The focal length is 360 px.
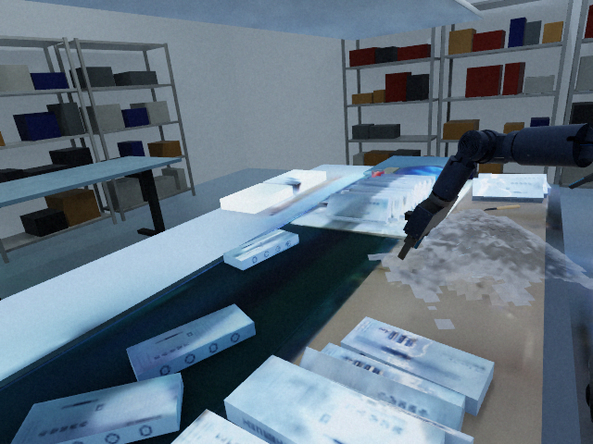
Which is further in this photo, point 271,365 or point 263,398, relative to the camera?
point 271,365

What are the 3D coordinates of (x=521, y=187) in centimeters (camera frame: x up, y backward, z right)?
(12.3, -129.3, 79.7)

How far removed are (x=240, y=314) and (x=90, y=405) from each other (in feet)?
0.945

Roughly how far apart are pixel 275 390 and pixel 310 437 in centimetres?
7.5

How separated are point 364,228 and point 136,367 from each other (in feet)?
2.551

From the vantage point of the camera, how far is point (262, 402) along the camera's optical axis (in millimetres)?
410

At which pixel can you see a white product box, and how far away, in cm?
(509, 187), 130.7 cm

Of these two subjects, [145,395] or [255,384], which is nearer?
[255,384]

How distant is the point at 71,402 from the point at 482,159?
2.844 ft

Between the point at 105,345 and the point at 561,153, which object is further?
the point at 105,345

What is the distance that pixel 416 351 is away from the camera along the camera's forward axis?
58.9 cm

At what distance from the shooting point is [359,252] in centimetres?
103.2

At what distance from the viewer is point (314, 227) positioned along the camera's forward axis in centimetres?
124.2

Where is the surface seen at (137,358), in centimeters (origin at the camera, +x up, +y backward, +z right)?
(-24.0, -64.2, -27.9)

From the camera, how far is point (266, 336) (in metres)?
0.716

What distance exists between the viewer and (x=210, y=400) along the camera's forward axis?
0.577 meters

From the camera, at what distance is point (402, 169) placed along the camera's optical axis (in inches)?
67.43

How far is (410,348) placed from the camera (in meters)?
0.598
